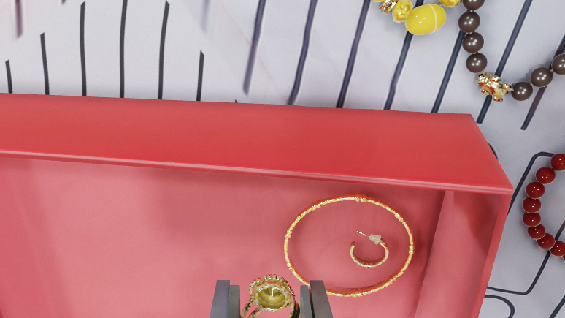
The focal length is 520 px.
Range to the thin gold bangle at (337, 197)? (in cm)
Approximately 23.3 centimeters.
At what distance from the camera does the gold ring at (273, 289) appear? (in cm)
16.4 centimeters.
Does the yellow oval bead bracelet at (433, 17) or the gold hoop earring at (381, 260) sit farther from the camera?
The gold hoop earring is more distant.
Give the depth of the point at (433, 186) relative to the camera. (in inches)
6.8 inches, roughly.
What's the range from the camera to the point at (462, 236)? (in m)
0.211 meters or so.
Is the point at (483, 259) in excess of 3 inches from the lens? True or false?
True
